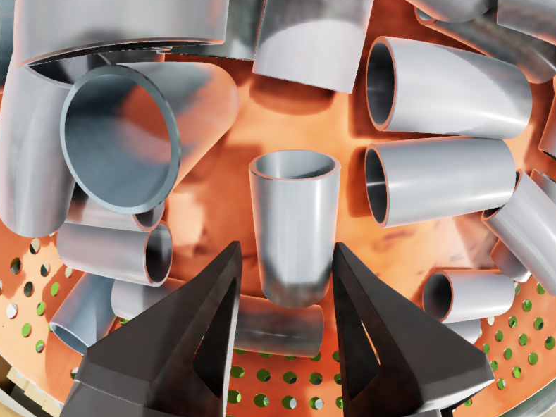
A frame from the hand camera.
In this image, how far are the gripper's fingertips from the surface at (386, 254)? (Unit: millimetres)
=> Close to 53mm.
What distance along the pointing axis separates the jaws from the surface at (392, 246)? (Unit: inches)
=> About 0.4in.
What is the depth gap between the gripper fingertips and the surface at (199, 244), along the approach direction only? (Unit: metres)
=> About 0.011m.
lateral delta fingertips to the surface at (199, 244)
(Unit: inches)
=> Roughly 1.7in left for the surface at (199, 244).
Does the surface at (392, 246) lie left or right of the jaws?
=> Going by the photo, right.
